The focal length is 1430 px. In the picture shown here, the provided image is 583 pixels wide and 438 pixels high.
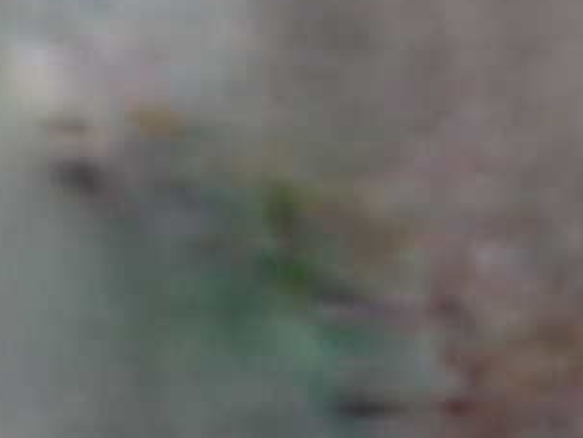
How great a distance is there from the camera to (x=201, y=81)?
73mm

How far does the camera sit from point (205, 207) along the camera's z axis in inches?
2.97

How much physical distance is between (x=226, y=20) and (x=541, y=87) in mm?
17

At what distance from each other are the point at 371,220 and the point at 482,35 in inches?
0.44

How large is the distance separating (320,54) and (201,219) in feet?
0.04

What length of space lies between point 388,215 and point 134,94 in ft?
0.05

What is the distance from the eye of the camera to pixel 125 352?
0.08 meters

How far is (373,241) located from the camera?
76 mm

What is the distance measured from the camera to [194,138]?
0.244 ft

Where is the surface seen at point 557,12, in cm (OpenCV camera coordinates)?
(1.4, -1.1, 7.4)

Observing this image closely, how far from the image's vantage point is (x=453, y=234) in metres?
0.08

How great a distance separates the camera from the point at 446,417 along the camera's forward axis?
3.13 inches

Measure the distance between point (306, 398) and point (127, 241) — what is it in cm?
1.3

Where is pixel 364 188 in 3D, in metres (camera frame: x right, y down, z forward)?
(0.004, -0.002, 0.075)

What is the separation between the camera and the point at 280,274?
0.251ft

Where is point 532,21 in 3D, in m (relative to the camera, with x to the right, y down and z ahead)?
(0.012, -0.010, 0.074)

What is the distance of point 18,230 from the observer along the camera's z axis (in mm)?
79
